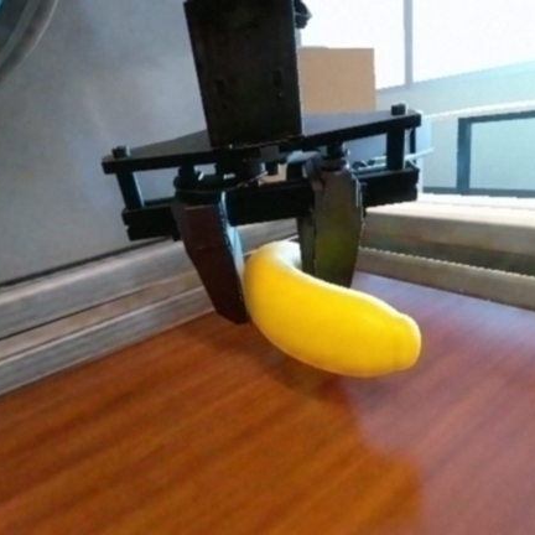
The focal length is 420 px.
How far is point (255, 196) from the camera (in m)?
0.136
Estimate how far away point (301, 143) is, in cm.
12.2
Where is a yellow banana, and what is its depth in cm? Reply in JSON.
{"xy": [334, 318], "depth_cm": 11.1}
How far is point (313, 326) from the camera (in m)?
0.115
